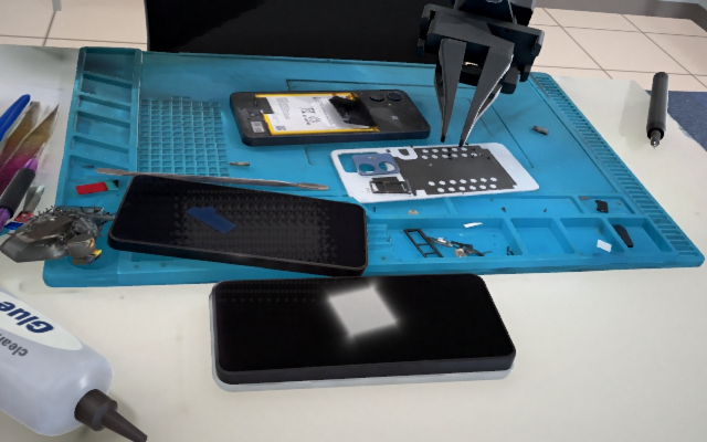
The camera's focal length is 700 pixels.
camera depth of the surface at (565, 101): 0.717 meters
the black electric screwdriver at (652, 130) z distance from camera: 0.673 meters
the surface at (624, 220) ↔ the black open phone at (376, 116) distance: 0.221 meters
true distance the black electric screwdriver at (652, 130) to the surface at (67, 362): 0.561 meters
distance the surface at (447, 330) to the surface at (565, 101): 0.386 meters
